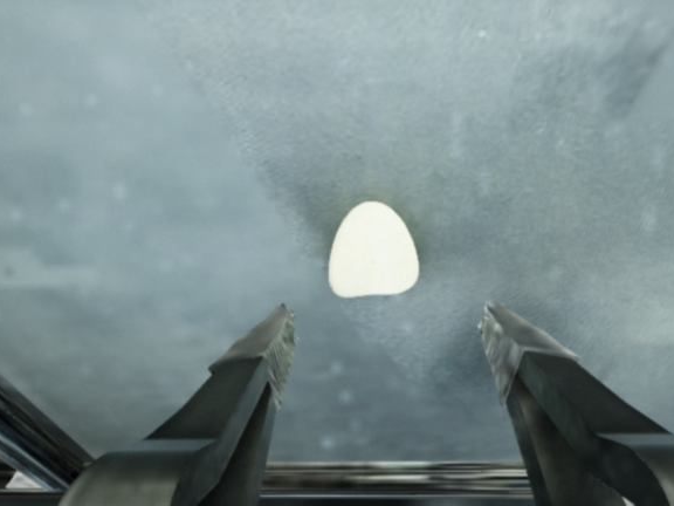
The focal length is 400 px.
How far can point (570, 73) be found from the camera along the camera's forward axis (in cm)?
11.7

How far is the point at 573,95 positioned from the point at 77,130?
0.537 ft

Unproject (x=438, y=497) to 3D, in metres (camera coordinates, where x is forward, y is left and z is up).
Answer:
(0.298, -0.078, -0.185)

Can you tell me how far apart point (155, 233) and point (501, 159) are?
0.454 feet

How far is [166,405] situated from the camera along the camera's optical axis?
26.2 cm

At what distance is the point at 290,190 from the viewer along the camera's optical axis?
0.151m

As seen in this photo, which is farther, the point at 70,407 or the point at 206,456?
the point at 70,407

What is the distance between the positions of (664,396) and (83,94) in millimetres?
326

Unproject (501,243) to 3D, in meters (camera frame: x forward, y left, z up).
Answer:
(0.161, -0.069, 0.004)

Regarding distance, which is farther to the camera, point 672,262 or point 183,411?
point 672,262

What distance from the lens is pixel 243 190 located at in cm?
15.3

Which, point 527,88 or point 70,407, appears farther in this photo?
point 70,407

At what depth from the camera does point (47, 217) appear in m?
0.168

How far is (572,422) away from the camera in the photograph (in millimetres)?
85

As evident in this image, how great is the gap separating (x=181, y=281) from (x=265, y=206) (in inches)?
2.38

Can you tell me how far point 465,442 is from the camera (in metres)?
0.278

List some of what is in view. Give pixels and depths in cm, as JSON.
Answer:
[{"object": "small pale food morsel", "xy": [368, 261], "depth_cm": 16.3}]

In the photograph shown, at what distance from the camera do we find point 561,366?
9.8 centimetres
